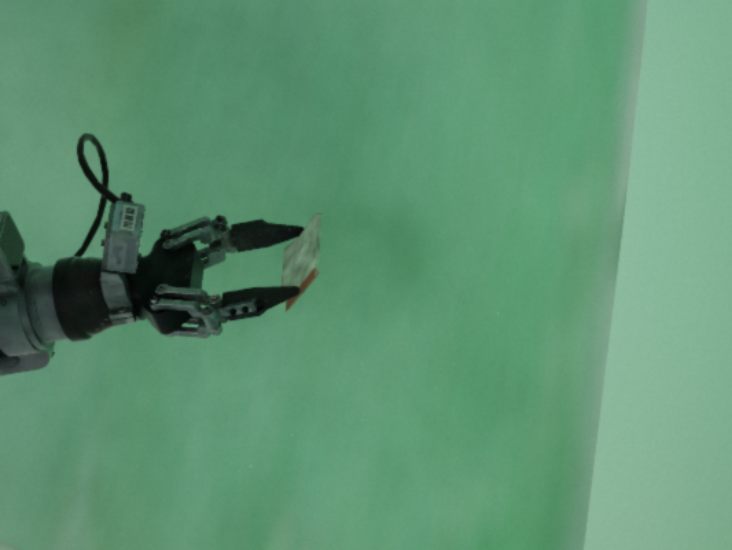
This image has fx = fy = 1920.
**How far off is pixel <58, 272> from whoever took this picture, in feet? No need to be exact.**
about 5 feet

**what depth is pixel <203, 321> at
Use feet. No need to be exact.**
about 5 feet

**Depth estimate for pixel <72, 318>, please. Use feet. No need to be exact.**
about 5 feet

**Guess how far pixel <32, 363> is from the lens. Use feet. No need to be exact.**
about 5 feet

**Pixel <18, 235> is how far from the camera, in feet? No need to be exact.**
about 5 feet

